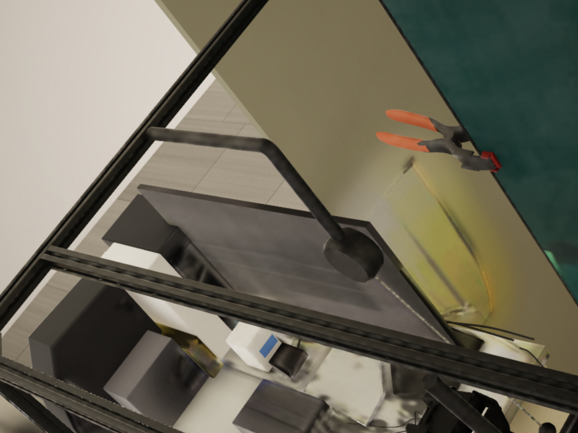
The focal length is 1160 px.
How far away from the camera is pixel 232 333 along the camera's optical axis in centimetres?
262.3

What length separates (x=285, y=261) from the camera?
94.36 inches

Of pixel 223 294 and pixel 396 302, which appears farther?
pixel 396 302

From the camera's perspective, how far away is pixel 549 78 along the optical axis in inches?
60.42

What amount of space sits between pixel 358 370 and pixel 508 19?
112.5 centimetres

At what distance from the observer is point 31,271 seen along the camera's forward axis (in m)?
1.294

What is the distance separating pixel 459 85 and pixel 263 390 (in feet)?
3.387

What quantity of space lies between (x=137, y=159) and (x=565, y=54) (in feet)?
1.837

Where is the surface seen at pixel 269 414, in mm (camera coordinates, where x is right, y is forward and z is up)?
(-41, 2418, -414)

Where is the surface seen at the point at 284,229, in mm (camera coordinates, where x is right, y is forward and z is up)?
(-8, 2254, -25)

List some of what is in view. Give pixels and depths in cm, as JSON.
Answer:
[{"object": "box", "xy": [269, 411], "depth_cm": 242.3}]

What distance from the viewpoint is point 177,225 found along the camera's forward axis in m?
2.637

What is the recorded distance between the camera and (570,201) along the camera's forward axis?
1.744 metres

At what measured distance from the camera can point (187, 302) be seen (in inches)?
43.57

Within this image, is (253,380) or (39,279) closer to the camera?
(39,279)

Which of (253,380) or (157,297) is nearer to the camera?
(157,297)

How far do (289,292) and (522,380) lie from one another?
175.8cm

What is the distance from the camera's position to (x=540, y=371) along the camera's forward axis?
0.787m
